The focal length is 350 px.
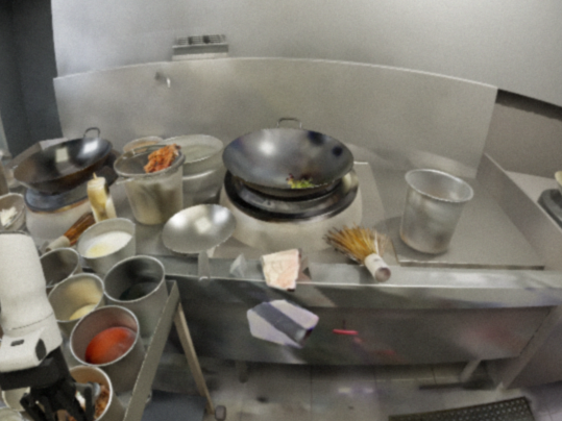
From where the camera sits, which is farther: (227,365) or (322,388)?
(227,365)

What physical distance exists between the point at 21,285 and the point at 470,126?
177.1 cm

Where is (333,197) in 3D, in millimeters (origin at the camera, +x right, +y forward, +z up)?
(167, 1103, 43)

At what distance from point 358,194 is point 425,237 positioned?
0.289 meters

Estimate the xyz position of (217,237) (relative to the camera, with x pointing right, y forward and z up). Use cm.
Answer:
(-19.3, 103.2, -7.9)

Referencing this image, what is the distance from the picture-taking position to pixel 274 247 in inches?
42.40

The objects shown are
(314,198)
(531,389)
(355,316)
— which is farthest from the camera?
(531,389)

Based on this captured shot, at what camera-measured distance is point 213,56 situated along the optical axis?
1.440 metres

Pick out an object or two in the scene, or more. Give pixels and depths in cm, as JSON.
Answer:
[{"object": "metal pot", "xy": [431, 217], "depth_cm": 98.5}, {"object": "bamboo wok brush", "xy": [369, 250], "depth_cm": 91.7}, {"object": "black wok", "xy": [56, 168], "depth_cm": 132.5}]

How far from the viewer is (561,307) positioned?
3.026 feet

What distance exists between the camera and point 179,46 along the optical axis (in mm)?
1426

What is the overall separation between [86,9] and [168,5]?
1.529 ft

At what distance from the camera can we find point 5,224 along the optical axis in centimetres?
107.8

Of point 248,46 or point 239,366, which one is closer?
point 239,366

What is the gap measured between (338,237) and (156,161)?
2.137 ft

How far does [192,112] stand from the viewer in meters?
1.576

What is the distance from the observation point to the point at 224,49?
4.720 feet

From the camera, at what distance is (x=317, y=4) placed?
1.331m
